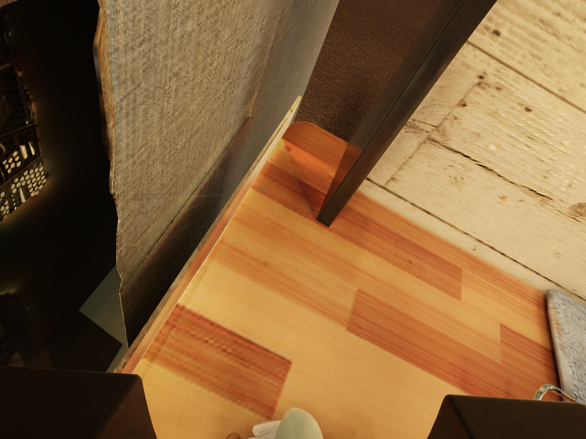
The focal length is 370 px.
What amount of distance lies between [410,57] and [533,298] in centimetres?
19.9

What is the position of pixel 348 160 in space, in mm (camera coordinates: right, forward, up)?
(36, 242, 38)

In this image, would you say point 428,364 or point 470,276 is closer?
point 428,364

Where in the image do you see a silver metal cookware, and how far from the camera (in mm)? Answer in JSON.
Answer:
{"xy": [539, 394], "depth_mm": 194}

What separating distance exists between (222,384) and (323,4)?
1.438ft

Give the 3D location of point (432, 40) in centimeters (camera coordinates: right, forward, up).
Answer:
(6.3, 16.7, 8.0)

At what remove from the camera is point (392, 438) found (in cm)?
18.3

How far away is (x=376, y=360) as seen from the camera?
0.204 m

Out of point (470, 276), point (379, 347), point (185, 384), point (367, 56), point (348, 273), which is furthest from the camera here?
point (367, 56)

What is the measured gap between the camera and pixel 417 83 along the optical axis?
16.9 centimetres

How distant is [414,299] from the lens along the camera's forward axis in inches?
9.32

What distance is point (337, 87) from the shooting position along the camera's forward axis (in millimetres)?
1341

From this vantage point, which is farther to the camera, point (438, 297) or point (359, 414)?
point (438, 297)

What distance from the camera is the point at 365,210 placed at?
0.266 meters

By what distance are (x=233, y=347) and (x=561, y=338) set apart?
222 millimetres

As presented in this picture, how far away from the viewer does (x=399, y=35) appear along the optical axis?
70.64 inches

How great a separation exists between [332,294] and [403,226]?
3.46 inches

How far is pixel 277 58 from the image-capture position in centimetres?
32.9
